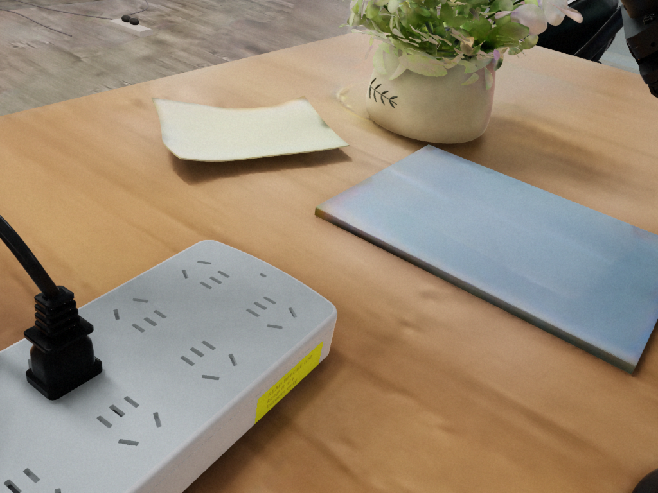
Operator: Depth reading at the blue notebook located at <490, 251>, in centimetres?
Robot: Around 40.4 centimetres
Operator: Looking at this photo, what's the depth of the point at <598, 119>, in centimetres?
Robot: Around 67.6 centimetres
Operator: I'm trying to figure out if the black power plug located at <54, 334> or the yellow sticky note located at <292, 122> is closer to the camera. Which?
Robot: The black power plug
